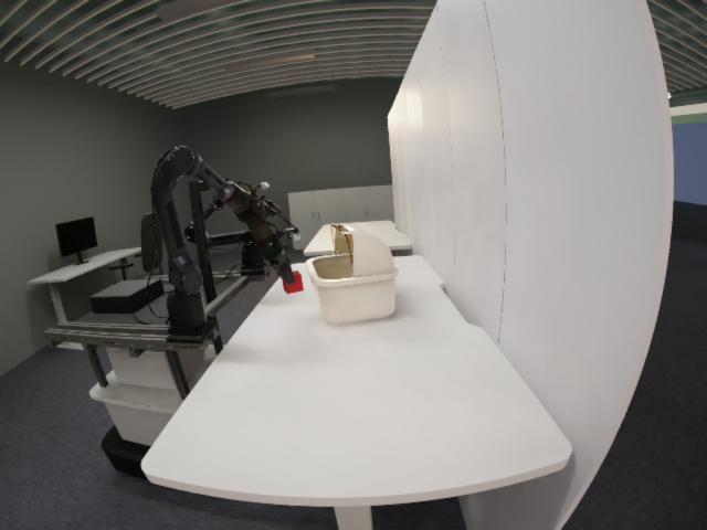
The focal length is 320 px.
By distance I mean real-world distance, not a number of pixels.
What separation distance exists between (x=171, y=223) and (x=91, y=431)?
166.0 centimetres

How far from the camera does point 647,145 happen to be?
22.7 centimetres

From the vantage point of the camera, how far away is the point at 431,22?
36.84 inches

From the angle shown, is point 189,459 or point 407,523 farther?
point 407,523

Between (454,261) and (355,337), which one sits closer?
(355,337)

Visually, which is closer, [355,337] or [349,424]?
[349,424]

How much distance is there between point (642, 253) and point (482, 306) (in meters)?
0.57

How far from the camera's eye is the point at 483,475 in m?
0.36

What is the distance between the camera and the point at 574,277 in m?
0.40

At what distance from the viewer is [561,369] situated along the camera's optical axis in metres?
0.43

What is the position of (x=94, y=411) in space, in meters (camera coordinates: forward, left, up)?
(1.454, 1.655, -0.935)

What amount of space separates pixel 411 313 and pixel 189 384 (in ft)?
2.84

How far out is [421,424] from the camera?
0.49 m

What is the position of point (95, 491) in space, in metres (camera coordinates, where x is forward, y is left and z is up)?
(0.884, 1.185, -1.043)

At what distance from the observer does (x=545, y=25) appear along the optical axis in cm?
34.7

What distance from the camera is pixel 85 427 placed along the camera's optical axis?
50.77 inches

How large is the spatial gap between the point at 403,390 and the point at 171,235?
0.61m
